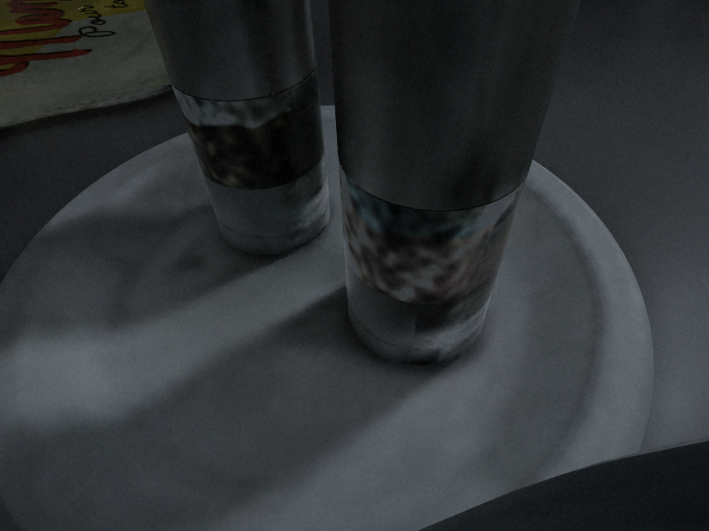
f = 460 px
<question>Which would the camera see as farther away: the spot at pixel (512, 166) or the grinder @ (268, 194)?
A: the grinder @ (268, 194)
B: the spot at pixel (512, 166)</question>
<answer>A: the grinder @ (268, 194)</answer>
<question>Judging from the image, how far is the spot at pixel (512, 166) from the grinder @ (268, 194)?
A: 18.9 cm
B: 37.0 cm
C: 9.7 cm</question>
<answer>C: 9.7 cm</answer>
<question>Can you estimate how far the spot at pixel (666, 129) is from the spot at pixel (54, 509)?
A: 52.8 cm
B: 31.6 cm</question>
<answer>B: 31.6 cm</answer>
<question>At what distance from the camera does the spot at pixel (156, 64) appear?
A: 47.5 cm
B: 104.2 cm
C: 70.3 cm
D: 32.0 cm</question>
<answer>D: 32.0 cm</answer>
